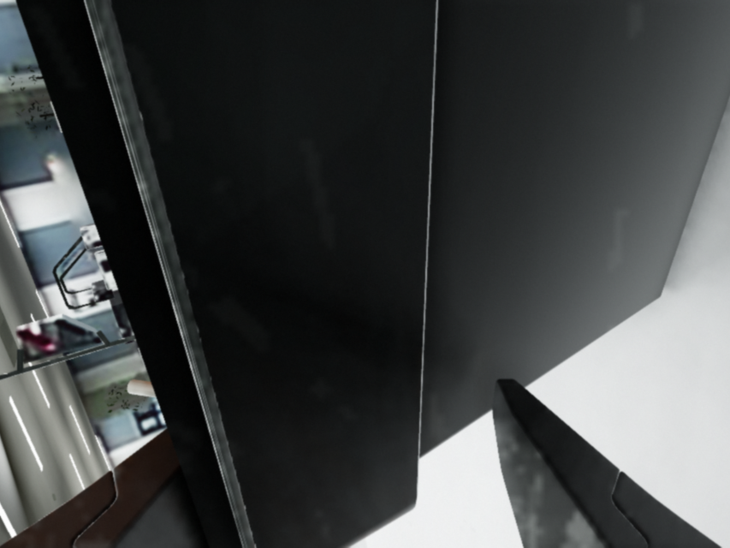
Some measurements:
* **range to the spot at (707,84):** 0.126 m
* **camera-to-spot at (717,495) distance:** 0.179 m
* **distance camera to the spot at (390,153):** 0.070 m
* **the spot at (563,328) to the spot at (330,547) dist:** 0.079 m
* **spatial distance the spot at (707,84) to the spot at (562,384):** 0.143 m
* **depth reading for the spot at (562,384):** 0.232 m
